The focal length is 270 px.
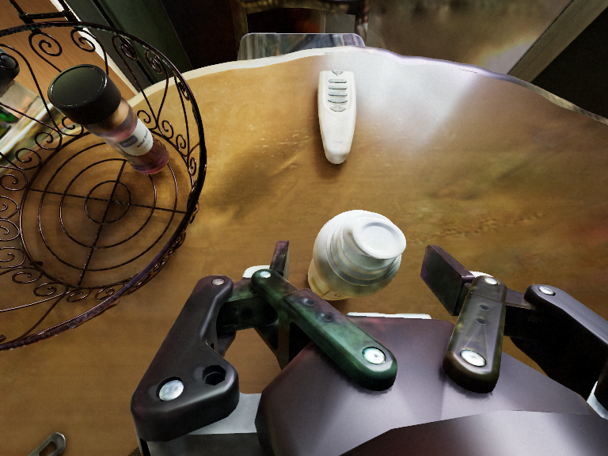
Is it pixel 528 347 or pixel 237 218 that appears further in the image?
pixel 237 218

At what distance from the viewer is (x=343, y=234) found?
0.131 metres

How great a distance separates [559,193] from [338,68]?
0.334 metres

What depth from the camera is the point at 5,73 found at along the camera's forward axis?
0.410 meters

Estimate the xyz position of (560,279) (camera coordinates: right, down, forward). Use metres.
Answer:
(0.295, 0.059, 0.315)

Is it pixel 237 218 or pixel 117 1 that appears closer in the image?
pixel 237 218

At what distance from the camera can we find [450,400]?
0.066 metres

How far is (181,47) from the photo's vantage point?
98.6 centimetres

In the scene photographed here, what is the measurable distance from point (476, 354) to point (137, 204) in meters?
0.364

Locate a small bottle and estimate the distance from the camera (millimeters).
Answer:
(153,157), 315 millimeters

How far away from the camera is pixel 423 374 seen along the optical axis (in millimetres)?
73

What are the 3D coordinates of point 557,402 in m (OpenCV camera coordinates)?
(0.062, 0.043, 0.067)

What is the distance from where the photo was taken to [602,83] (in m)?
0.725

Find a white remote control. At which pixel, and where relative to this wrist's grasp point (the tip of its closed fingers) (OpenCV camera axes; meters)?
[336,144], offset (0.009, -0.116, 0.165)

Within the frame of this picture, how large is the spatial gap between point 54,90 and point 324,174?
270mm

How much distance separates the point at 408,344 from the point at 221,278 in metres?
0.073

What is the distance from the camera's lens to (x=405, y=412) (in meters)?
0.063

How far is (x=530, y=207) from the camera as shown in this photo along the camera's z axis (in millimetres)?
339

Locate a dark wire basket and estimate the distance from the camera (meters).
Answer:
(18,343), 0.194 meters
